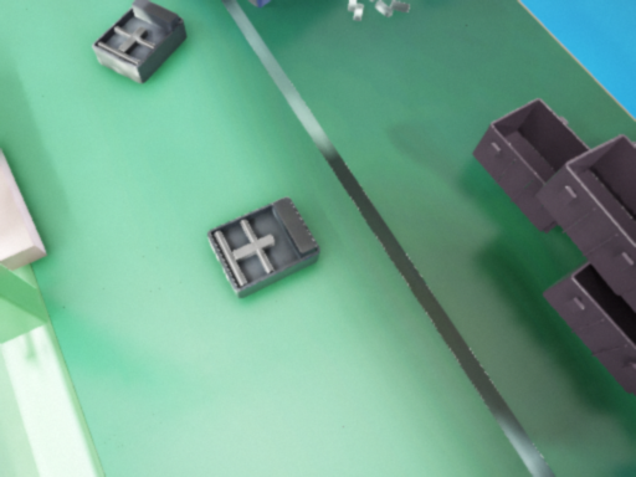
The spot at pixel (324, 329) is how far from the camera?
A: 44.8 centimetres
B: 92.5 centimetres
A
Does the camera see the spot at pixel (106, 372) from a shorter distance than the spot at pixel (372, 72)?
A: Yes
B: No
A
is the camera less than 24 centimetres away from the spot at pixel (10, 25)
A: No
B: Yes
A
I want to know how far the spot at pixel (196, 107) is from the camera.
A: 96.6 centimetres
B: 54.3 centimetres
B
